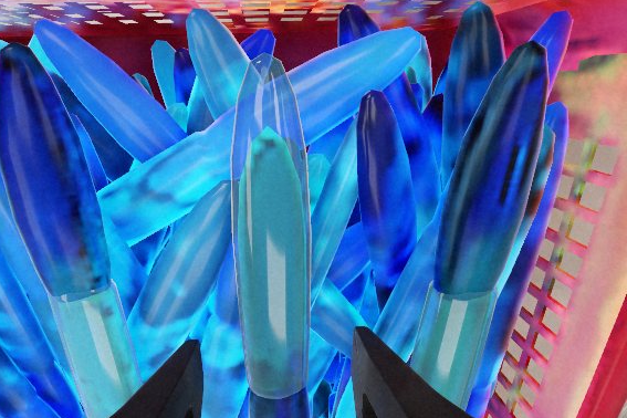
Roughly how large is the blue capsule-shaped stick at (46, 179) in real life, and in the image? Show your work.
Real span ≈ 4.8 cm
Opposite edges: (7, 45), (80, 291)
Apparent span = √((80 − 7)² + (291 − 45)²) = 257 px
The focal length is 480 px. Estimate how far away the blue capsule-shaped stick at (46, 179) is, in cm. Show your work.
Distance from the camera = focal length × real span ÷ apparent span = 480 × 4.8 ÷ 257 = 9.0 cm
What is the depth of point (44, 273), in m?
0.098
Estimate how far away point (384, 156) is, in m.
0.095
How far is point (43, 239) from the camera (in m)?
0.093
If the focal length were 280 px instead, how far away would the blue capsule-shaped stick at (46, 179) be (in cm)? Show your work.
Distance from the camera = focal length × real span ÷ apparent span = 280 × 4.8 ÷ 257 = 5.2 cm
